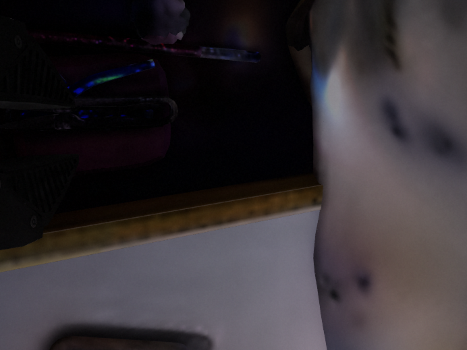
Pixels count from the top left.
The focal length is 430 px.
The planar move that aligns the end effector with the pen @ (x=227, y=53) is 8.1 cm to the right and 5.7 cm up.
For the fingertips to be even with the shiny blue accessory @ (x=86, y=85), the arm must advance 6.9 cm.
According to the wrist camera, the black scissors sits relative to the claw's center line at 0.4 cm up.
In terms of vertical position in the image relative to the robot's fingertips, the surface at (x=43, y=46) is further up.
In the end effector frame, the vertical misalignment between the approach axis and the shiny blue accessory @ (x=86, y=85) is 2.7 cm up.
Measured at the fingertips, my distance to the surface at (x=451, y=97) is 20.4 cm.
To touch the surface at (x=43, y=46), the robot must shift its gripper 4.4 cm to the left, 5.6 cm up and 9.4 cm forward.
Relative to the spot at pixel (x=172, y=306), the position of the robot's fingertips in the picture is higher.
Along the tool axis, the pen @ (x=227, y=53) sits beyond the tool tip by 14.0 cm.
